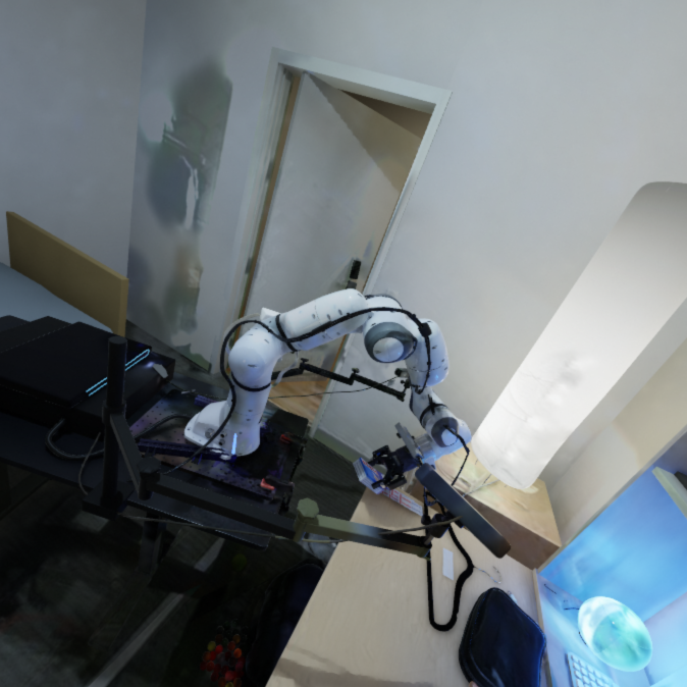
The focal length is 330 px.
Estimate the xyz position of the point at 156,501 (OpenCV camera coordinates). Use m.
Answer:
(-0.455, 0.385, 0.771)

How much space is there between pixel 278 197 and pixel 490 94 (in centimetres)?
117.9

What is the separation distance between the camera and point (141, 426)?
3.073 ft

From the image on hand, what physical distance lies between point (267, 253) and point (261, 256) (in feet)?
0.150

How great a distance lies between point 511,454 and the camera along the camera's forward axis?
4.132 ft

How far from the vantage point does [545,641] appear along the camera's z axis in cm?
80.5

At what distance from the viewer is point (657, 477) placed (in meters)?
0.818

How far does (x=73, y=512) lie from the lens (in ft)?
4.483

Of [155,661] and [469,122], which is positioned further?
[469,122]

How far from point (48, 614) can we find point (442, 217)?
225.9 cm

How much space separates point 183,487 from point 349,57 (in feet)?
6.701

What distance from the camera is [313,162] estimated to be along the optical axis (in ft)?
6.731

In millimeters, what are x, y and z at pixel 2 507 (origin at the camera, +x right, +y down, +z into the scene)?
(-1325, 635, 1200)

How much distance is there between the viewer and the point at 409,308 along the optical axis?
6.159ft

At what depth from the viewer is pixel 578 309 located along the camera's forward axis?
3.667ft

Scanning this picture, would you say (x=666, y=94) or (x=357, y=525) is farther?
(x=666, y=94)

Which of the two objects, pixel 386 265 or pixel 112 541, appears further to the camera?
pixel 386 265
